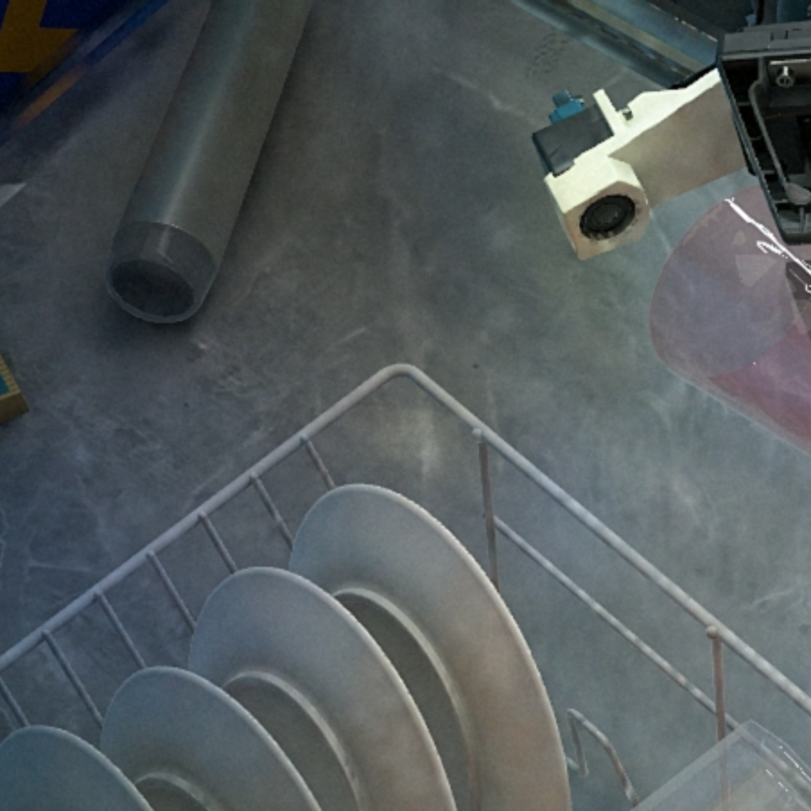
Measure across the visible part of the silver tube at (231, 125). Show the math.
Real size ≈ 4.3 cm
Edges: (170, 103), (265, 137)
Apparent size = √((265 − 170)² + (137 − 103)²) = 101 px
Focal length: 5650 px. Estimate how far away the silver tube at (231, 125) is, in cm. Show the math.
Distance = focal length × real size ÷ apparent size = 5650 × 4.3 ÷ 101 = 240.5 cm
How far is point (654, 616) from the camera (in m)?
2.244
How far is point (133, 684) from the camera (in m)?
2.087
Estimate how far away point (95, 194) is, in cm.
245.8
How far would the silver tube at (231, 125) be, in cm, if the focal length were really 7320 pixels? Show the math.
Distance = focal length × real size ÷ apparent size = 7320 × 4.3 ÷ 101 = 311.6 cm
